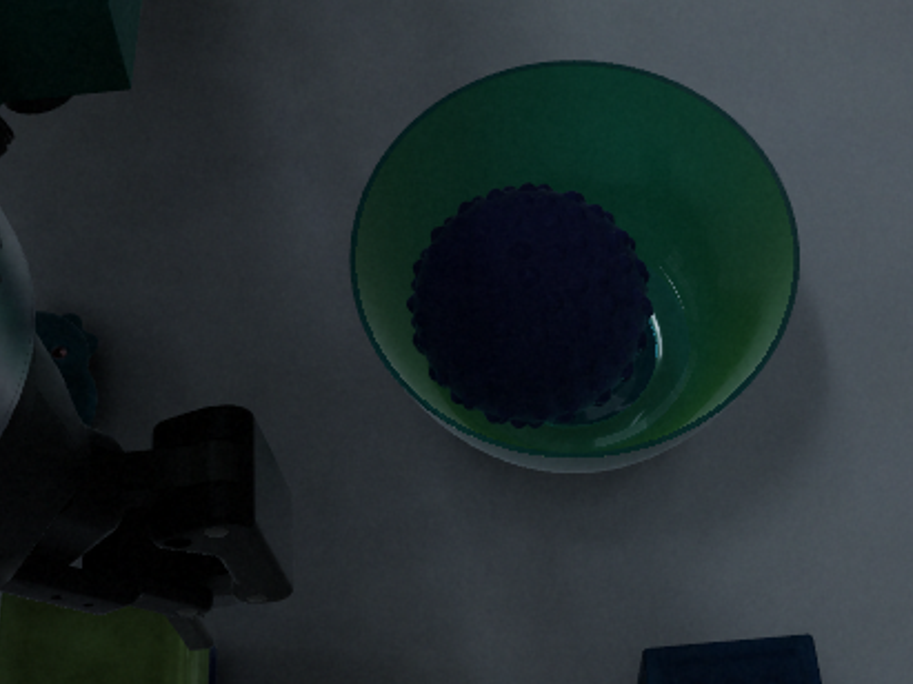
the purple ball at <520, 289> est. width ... 3.2 inches
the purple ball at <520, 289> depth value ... 22.9 inches
